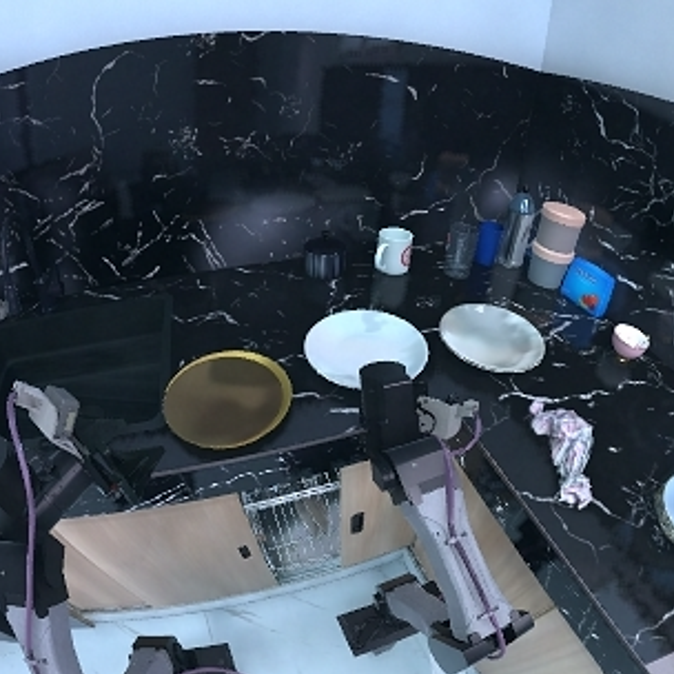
**Question:** Does the white mug near (393, 256) lie beyond 570 mm of the camera? Yes or no?
**Answer:** yes

**Question:** Distance of pixel (311, 36) relative to the silver cylindrical container near (515, 247)?
**Answer:** ~808 mm

**Question:** Note to self: check how much farther pixel (256, 187) is from the camera than the brown plate near (236, 415).
**Answer:** ~304 mm

**Question:** 2000 mm — is the silver cylindrical container near (515, 247) closer than that to the camera? Yes or no?
**Answer:** yes

**Question:** Between pixel (87, 202) and the white mug near (393, 256), how far is it?
**Answer:** ~793 mm

